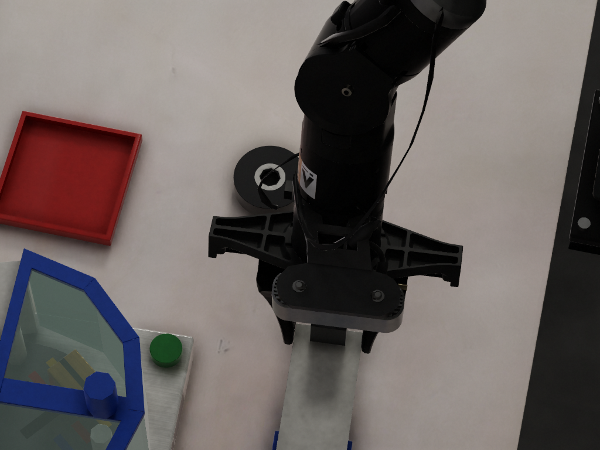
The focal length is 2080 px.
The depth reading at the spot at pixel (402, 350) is 1.43 meters.
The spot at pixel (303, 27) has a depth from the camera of 1.56 meters.
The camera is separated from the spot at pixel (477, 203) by 1.49 meters.
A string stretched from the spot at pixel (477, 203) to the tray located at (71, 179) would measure 0.29 meters.
